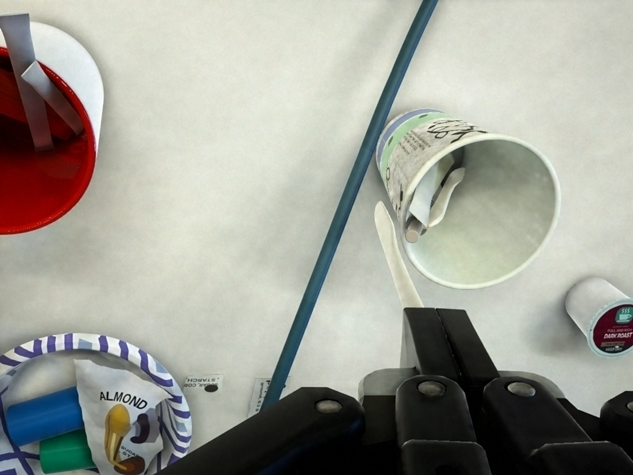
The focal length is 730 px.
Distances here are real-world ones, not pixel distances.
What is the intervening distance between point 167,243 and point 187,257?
0.054 ft

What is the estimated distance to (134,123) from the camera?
446 millimetres

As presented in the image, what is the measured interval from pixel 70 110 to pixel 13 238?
128 millimetres

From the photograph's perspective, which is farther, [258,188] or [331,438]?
[258,188]

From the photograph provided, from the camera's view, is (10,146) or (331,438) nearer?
(331,438)

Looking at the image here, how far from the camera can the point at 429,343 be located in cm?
14.9

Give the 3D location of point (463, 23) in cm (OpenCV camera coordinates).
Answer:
(9.2, -13.4, 45.5)

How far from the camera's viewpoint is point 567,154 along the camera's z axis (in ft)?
1.66

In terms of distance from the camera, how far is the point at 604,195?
52.5 cm

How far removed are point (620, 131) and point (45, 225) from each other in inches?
15.06

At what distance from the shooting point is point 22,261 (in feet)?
1.54

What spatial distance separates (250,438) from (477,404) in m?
0.05

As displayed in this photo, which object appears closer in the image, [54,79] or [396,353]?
[54,79]

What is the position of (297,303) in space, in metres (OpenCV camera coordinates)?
(-0.013, 0.047, 0.519)

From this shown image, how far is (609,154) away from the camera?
1.678ft

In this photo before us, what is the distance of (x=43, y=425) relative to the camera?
48.7 cm

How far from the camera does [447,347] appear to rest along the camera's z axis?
0.15 metres

